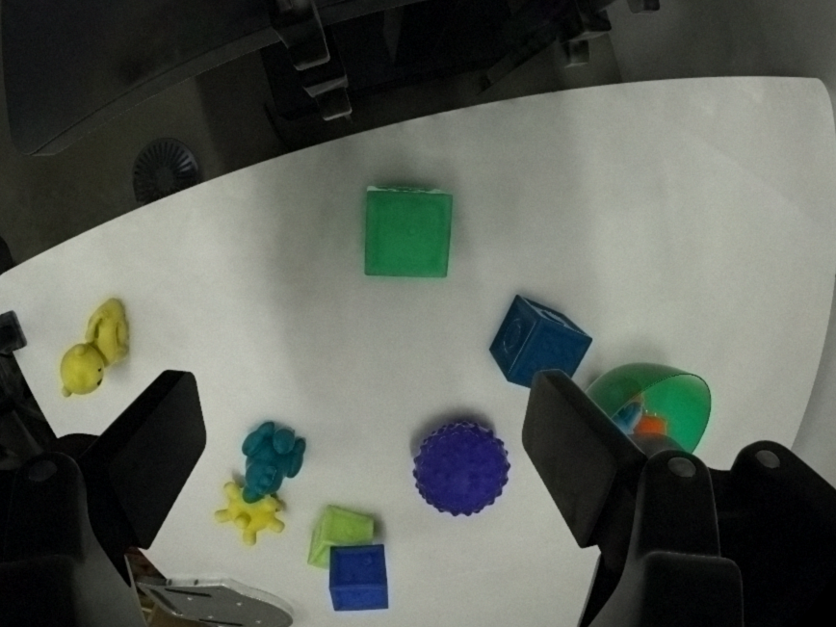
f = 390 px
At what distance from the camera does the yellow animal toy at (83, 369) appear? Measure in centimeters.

26 centimeters

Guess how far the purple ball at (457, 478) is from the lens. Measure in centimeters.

26 centimeters

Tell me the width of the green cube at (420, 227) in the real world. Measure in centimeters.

5 centimeters

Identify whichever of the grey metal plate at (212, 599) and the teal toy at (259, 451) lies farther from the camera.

The grey metal plate

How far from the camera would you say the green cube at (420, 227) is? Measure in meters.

0.24 meters

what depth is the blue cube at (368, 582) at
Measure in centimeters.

27 centimeters

